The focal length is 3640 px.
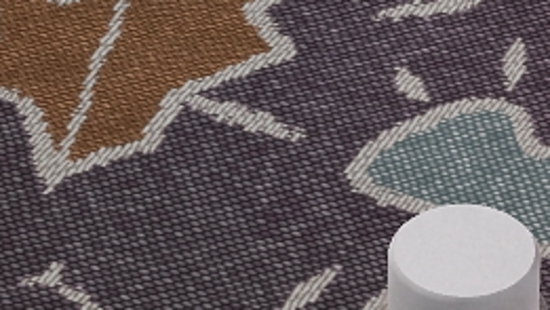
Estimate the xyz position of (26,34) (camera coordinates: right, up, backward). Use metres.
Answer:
(-0.082, 0.040, -1.202)

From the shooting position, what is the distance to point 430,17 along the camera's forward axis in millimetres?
1205

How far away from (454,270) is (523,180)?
0.371 m

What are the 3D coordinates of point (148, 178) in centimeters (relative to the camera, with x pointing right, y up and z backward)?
(-4.0, -0.7, -114.6)

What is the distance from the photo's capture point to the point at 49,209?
3.724 feet

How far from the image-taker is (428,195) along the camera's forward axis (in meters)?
1.136

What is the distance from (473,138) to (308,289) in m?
0.087

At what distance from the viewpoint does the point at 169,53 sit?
119.2cm

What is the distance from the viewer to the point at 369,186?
114.0 cm

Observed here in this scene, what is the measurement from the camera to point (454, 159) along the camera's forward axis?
114.8cm

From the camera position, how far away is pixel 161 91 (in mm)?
1178

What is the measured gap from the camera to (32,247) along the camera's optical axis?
1121 mm

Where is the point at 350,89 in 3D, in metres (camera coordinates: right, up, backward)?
(0.024, 0.021, -1.177)

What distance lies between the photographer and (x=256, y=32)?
47.35 inches
